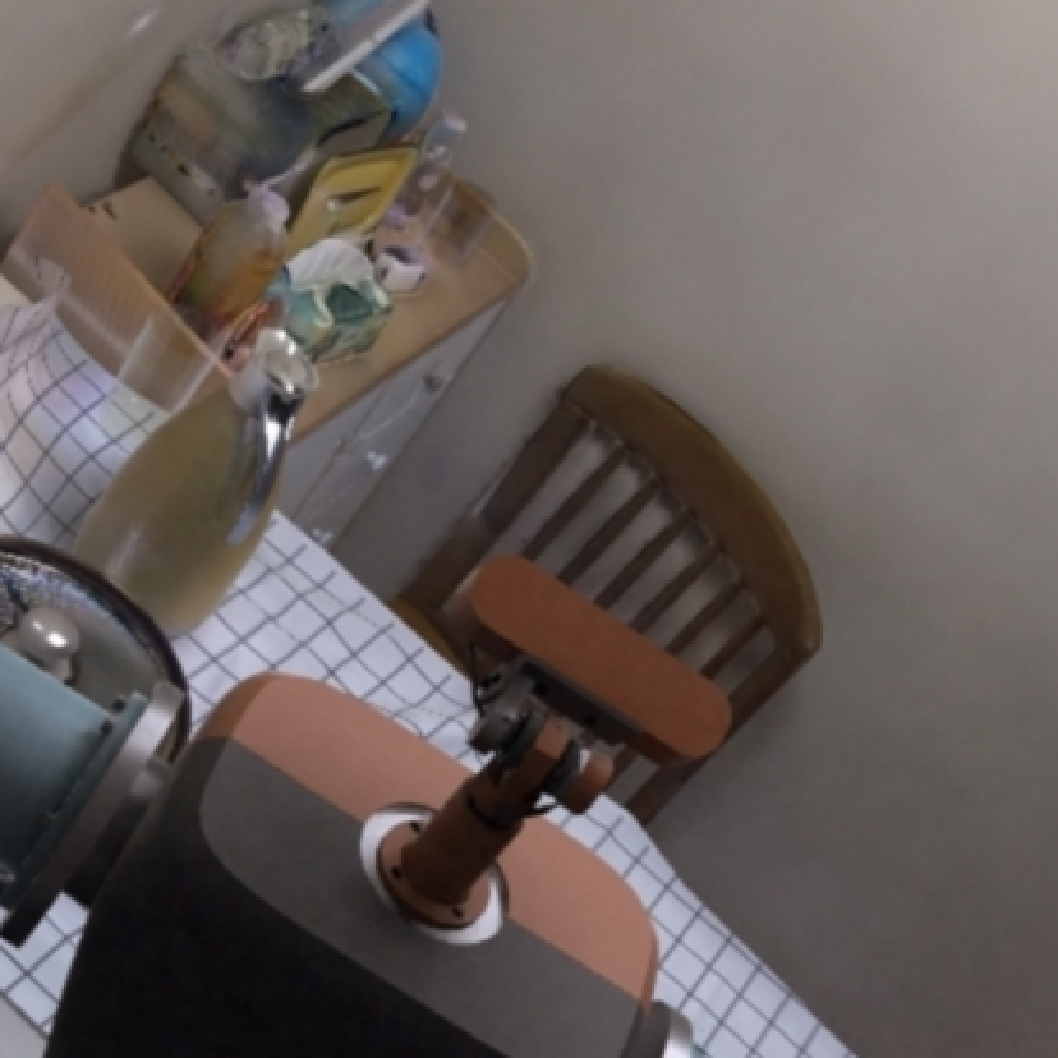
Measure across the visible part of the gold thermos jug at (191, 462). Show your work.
Physical size: about 12.4 cm
Endpoints: (149, 434), (270, 515)
Size in the image = sqrt((270 - 149)^2 + (515 - 434)^2) = 146 px
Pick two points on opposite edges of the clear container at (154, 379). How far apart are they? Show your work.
Physical size: about 14.2 cm
Endpoints: (115, 440), (198, 314)
Size in the image = sqrt((198 - 115)^2 + (440 - 314)^2) = 151 px
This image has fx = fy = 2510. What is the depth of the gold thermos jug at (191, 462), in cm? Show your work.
Distance = focal length * physical size / size in the image = 2510 * 12.4 / 146 = 213.2 cm
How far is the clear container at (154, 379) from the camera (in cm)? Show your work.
Distance = focal length * physical size / size in the image = 2510 * 14.2 / 151 = 236.0 cm
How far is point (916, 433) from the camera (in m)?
2.780
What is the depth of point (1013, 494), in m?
2.757
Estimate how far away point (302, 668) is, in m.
2.283
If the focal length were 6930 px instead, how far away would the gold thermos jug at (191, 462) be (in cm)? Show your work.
Distance = focal length * physical size / size in the image = 6930 * 12.4 / 146 = 588.6 cm
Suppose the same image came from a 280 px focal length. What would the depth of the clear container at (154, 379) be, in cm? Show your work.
Distance = focal length * physical size / size in the image = 280 * 14.2 / 151 = 26.3 cm
